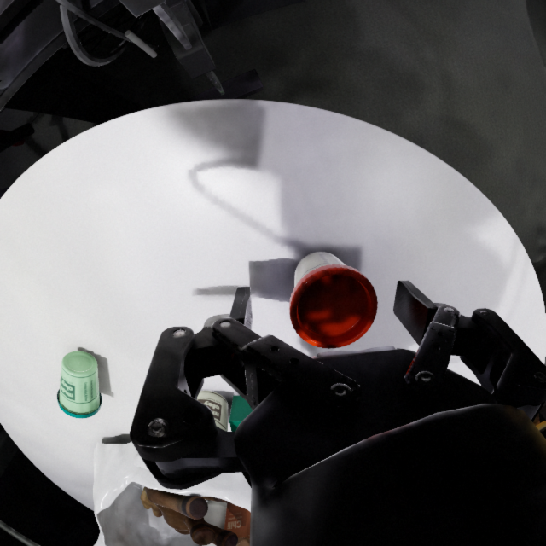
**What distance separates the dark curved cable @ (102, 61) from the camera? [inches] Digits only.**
4.6

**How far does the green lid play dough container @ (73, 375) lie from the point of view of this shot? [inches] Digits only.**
8.0

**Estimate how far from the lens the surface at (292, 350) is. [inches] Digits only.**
3.5

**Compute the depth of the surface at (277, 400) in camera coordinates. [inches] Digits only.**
3.0

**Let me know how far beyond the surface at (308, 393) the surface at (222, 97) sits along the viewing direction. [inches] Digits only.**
23.3

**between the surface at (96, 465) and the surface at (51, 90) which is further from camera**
surface at (96, 465)

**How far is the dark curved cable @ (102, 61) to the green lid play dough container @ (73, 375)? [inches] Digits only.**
9.9

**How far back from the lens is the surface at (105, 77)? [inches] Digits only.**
12.3

